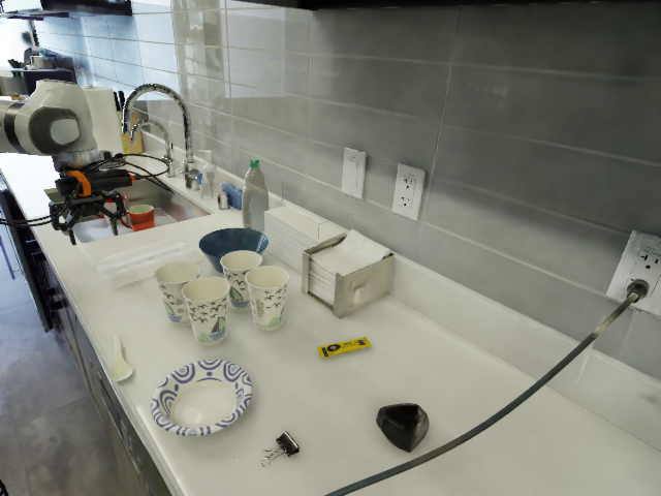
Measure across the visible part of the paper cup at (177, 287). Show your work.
Real size ≈ 13.3 cm
Opposite edges: (177, 261), (177, 326)
Size in pixels = 326 − 261 = 65 px
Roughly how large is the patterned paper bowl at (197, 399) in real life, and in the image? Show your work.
Real size ≈ 14.9 cm
Opposite edges: (152, 397), (250, 397)
Size in pixels = 250 − 152 = 98 px
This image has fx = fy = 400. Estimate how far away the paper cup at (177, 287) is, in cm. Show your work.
Distance = focal length × real size ÷ size in pixels = 400 × 13.3 ÷ 65 = 81.8 cm
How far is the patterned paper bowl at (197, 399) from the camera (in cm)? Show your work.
Distance = focal length × real size ÷ size in pixels = 400 × 14.9 ÷ 98 = 60.8 cm
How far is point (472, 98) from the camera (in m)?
0.709
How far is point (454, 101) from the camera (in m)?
0.735
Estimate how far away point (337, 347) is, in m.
0.774
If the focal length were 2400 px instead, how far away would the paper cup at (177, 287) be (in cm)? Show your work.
Distance = focal length × real size ÷ size in pixels = 2400 × 13.3 ÷ 65 = 491.1 cm
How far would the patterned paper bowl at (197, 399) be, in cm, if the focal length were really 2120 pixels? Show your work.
Distance = focal length × real size ÷ size in pixels = 2120 × 14.9 ÷ 98 = 322.3 cm
